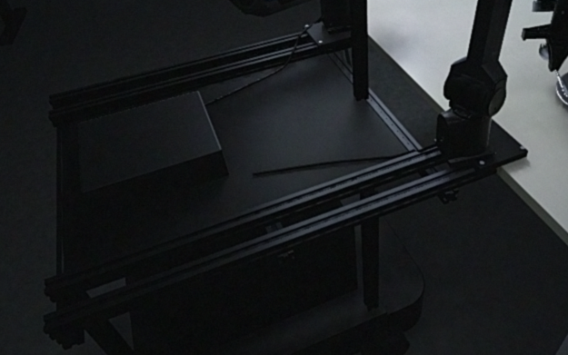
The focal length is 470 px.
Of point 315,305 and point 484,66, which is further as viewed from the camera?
point 315,305

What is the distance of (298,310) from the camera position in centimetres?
126.2

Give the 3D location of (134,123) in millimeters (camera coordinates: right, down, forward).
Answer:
(-310, -112, 1039)

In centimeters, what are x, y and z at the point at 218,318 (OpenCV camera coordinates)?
(-15.4, 33.9, 116.2)

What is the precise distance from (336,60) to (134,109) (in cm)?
53.1

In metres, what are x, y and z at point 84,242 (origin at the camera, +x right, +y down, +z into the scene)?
(-0.359, 0.119, 0.910)

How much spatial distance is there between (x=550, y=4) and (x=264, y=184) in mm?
715

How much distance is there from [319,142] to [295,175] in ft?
0.357

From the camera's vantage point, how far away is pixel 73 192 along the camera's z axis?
101.5 cm

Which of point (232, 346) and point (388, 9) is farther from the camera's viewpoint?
point (388, 9)

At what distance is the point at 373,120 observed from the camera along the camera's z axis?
1.055 meters

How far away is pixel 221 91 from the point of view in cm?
121.7

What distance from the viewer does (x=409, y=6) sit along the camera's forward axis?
1390 mm

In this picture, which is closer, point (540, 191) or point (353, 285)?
point (540, 191)

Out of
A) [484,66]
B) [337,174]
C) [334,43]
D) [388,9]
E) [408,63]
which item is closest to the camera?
[484,66]

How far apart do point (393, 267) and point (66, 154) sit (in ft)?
2.991

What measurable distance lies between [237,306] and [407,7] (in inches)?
38.58

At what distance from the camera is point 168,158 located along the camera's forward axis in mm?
942

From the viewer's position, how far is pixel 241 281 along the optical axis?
110.1cm

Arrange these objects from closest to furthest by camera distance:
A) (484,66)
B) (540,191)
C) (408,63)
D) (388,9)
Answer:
(484,66) < (540,191) < (408,63) < (388,9)

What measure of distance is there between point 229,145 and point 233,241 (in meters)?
0.229

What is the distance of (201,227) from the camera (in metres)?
0.863

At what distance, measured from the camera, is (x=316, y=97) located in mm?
1146
